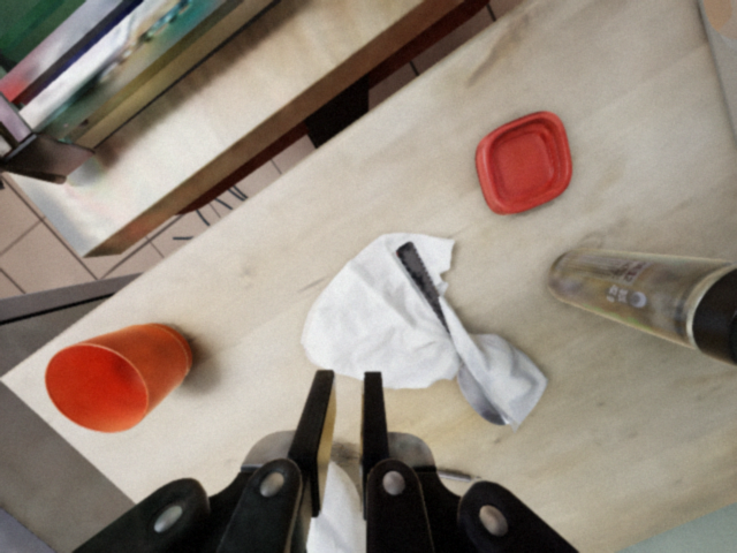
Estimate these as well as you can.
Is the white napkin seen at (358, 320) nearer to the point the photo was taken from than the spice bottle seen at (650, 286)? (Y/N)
N
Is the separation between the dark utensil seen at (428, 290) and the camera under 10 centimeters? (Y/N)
N
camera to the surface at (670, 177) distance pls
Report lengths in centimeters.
18.2 centimeters or so.
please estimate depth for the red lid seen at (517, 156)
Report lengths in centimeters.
The depth is 17.5 centimeters.
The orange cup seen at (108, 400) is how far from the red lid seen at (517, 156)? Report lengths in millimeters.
roughly 386 millimeters
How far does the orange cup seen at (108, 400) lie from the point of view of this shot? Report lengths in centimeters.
I'd estimate 19.0 centimeters.
